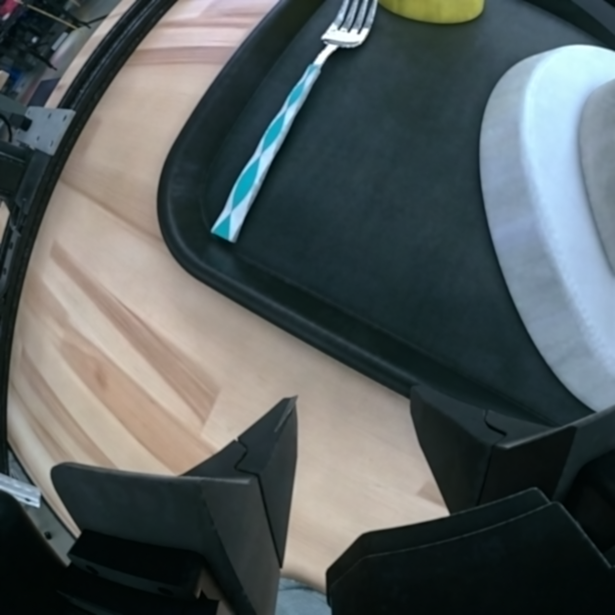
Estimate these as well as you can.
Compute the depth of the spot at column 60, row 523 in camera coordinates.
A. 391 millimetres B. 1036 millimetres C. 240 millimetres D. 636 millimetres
C
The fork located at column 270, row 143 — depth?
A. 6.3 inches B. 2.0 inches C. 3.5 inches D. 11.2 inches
A
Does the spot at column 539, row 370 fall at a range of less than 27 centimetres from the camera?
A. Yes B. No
A
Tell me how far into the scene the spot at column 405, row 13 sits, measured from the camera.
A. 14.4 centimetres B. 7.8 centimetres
A
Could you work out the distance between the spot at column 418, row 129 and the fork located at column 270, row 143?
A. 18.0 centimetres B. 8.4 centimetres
B
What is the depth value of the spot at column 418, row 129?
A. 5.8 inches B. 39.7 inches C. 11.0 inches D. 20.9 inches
A
